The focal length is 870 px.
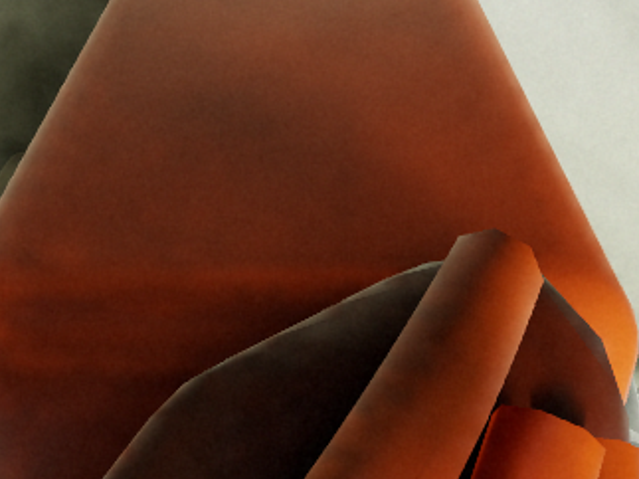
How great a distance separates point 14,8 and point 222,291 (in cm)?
19.4

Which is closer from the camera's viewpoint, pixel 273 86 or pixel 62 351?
pixel 62 351

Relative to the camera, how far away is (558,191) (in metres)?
0.098

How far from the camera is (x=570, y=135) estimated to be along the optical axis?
0.260 m

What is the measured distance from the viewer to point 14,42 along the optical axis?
9.90 inches

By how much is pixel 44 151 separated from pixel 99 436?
3.7 cm

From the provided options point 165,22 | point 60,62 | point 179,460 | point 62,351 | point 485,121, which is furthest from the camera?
point 60,62

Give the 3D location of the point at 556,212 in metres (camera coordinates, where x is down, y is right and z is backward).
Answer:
(-0.003, 0.026, -0.094)

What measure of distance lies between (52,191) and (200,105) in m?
0.026

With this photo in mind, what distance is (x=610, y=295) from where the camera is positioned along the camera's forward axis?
0.084 m

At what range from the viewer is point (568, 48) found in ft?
0.803

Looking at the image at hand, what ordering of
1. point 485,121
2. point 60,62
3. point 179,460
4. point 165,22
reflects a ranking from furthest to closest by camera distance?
1. point 60,62
2. point 165,22
3. point 485,121
4. point 179,460

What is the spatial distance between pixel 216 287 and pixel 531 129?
0.163ft

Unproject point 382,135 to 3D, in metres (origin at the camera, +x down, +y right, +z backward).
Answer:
(-0.013, 0.008, -0.108)

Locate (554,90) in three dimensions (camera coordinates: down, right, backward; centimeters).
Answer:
(-4.3, 6.8, -25.2)

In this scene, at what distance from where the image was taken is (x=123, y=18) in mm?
141

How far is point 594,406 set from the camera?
0.217 feet

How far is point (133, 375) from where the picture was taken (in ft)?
0.268

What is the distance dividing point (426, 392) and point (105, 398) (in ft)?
0.152

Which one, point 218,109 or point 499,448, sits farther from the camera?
point 218,109

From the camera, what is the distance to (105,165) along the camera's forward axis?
101 mm

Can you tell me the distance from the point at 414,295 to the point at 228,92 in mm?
63

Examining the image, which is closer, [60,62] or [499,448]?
[499,448]
